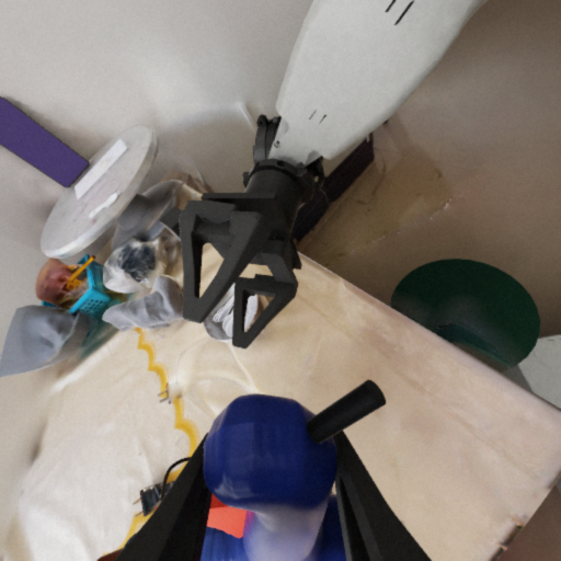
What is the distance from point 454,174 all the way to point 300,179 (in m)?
1.306

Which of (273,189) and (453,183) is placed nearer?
(273,189)

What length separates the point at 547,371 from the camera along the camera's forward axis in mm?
585

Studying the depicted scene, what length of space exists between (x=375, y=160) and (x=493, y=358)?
4.088ft

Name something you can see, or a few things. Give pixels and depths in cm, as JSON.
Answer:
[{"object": "grey cloth", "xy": [50, 342], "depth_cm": 47.6}, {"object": "grey cake turntable", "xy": [133, 214], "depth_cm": 55.6}, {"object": "grey towel", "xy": [163, 309], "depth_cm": 41.7}]

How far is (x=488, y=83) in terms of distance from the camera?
50.42 inches

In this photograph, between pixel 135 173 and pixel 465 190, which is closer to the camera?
pixel 135 173

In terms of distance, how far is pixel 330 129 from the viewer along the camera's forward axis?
206 mm

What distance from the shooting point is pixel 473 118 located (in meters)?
1.234

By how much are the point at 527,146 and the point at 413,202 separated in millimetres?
494

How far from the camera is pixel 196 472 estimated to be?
0.080m

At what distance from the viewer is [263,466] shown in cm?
7.1

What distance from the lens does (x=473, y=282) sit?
23.88 inches

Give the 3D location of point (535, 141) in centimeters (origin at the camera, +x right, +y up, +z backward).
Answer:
(112.0, 60.9, -105.4)

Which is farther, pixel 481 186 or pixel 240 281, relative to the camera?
pixel 481 186

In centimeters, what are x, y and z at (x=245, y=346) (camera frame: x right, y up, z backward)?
(-3.2, -6.1, -22.1)

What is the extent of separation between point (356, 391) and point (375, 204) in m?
1.383

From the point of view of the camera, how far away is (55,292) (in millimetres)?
524
